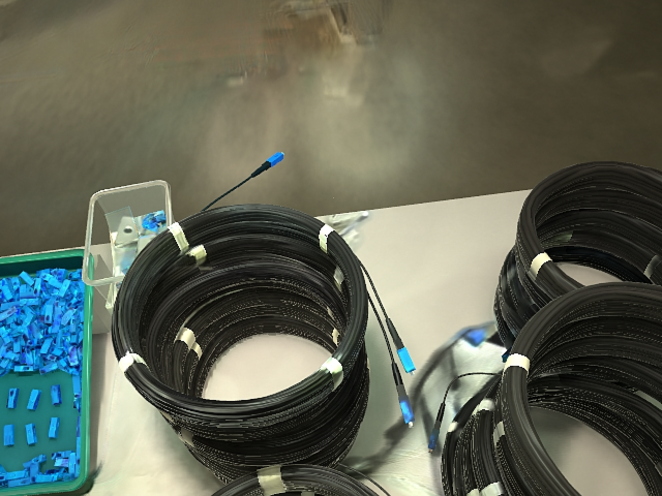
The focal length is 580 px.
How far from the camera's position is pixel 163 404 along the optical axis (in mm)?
538

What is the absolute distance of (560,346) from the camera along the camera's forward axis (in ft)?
2.005

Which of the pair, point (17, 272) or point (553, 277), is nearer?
point (553, 277)

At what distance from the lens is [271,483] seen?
0.608 metres

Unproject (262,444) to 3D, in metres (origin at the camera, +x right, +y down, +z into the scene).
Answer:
(-0.069, 0.198, 0.578)

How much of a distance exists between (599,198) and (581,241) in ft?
0.304

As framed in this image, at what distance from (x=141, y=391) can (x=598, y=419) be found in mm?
557

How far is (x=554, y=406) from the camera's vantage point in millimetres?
762

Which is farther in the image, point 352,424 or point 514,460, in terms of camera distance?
point 352,424

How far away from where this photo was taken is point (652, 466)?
2.225ft

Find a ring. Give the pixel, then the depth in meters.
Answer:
(634,182), 0.778 meters

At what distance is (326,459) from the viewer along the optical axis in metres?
0.655

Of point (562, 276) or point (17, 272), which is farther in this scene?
point (17, 272)

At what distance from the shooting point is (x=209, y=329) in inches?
31.72

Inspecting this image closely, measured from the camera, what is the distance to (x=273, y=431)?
574 millimetres

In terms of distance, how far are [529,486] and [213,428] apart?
287mm

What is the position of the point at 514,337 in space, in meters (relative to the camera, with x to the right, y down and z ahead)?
(0.255, 0.124, 0.799)

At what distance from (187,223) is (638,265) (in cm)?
65.5
